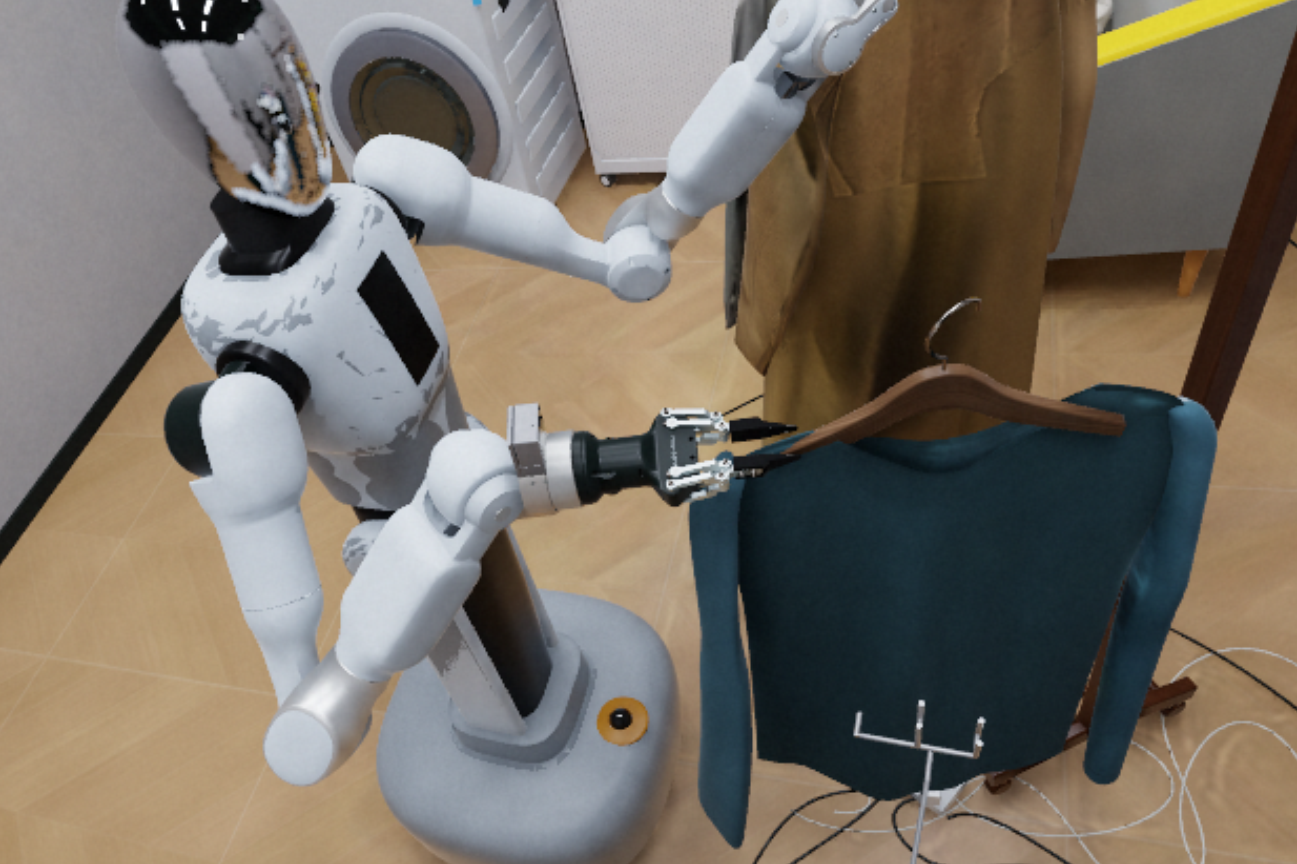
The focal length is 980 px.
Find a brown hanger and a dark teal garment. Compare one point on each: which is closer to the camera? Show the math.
Brown hanger: at (934, 394), depth ≈ 79.7 cm
Dark teal garment: at (938, 528), depth ≈ 91.8 cm
Compare the depths: 79.7 < 91.8
Answer: brown hanger
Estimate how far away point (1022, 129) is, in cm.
145.9
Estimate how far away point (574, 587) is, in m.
2.31
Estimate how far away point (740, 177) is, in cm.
121.6
